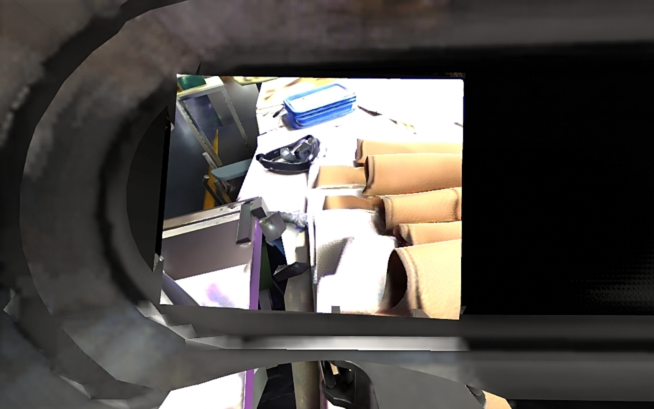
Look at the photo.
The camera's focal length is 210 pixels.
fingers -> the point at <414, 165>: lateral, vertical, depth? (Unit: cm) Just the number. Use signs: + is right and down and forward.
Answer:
[+12.6, -20.4, +21.8]
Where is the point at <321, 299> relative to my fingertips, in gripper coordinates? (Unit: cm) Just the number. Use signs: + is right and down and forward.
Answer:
[-5.6, +2.1, +10.7]
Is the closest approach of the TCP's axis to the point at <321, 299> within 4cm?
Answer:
No.
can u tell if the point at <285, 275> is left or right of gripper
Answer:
left
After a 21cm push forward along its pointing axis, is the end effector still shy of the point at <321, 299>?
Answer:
No.
